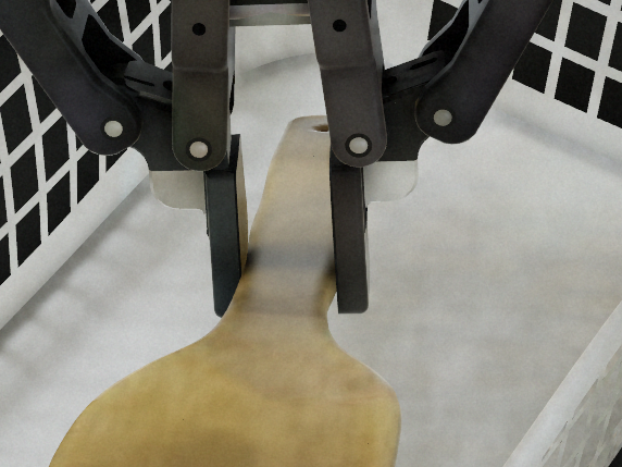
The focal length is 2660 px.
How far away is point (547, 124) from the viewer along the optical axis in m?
0.79

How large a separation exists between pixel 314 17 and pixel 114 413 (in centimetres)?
10.1

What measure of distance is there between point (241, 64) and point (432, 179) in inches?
2.79

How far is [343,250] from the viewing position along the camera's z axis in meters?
0.59

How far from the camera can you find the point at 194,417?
50.4 centimetres

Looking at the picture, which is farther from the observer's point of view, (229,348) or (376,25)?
(376,25)

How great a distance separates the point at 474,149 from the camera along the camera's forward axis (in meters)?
0.79

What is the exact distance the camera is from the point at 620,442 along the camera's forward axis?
71.4 cm

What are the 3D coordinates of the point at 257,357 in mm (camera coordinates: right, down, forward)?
(-11, 25, 534)

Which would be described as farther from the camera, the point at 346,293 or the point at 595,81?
the point at 595,81

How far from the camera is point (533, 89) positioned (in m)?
0.79

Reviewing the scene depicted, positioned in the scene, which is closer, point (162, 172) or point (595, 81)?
point (162, 172)

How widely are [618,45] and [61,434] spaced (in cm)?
22.8

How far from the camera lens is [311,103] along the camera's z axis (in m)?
0.80

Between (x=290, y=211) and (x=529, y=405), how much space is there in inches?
4.52

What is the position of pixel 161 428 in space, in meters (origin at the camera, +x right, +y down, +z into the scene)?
(-0.028, 0.037, 0.499)

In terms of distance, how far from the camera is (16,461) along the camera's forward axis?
27.59 inches
